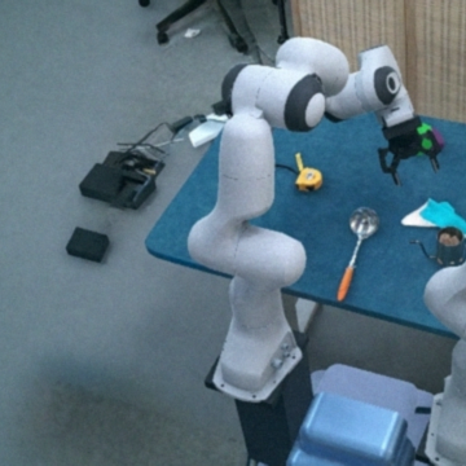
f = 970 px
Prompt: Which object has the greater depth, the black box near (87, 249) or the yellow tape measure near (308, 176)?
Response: The black box

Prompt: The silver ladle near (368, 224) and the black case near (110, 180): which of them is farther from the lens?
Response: The black case

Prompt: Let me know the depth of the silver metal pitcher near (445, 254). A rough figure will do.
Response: Approx. 2.3 metres

